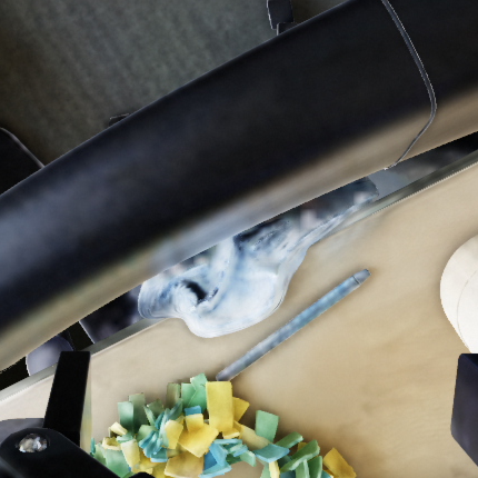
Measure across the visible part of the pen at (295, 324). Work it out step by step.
Physical span ≈ 14.3 cm
Endpoints: (218, 381), (368, 271)
Span in the image = sqrt((368 - 218)^2 + (381 - 271)^2) = 186 px
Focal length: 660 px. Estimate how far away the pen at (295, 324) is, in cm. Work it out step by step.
Distance from the camera = focal length * physical span / span in the image = 660 * 14.3 / 186 = 50.7 cm
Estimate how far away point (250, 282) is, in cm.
48.4
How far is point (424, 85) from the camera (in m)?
0.306
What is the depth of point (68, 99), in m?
1.257
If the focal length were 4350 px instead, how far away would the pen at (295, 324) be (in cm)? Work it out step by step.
Distance from the camera = focal length * physical span / span in the image = 4350 * 14.3 / 186 = 334.4 cm
